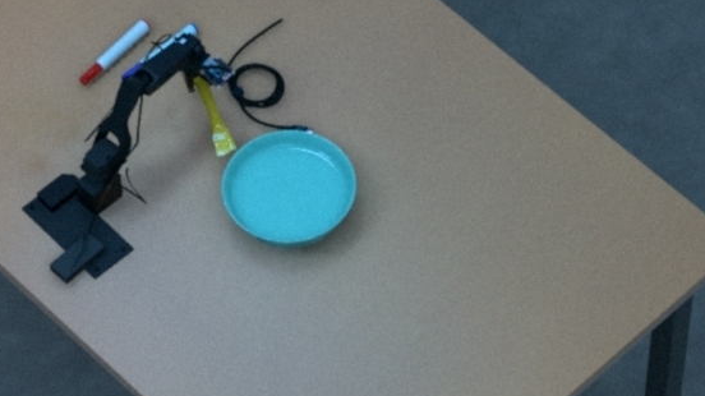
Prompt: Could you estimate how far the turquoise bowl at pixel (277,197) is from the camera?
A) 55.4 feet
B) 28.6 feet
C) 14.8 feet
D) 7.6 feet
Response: C

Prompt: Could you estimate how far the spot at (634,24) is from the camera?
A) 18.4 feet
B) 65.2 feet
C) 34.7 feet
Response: A

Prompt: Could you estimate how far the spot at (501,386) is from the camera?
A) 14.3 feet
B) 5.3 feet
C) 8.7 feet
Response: A

